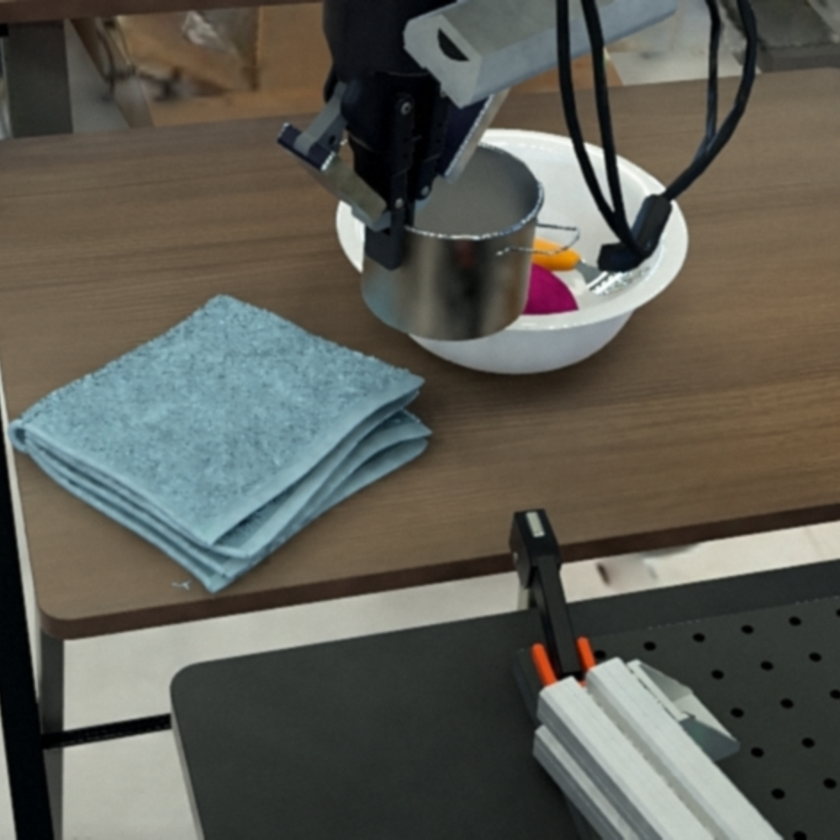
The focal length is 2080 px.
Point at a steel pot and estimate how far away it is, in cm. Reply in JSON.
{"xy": [490, 203], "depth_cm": 111.0}
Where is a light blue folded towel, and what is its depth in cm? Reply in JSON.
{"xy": [148, 428], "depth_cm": 112.1}
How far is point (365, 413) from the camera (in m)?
1.13
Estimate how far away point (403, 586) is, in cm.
109.6
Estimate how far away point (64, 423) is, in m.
1.12
